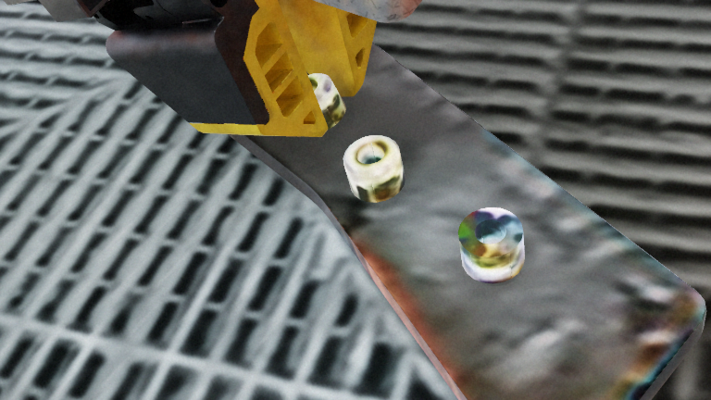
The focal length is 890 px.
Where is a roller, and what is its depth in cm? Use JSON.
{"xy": [380, 161], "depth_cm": 27.5}
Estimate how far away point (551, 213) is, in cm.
26.7
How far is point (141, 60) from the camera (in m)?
0.27
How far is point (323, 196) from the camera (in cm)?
28.8
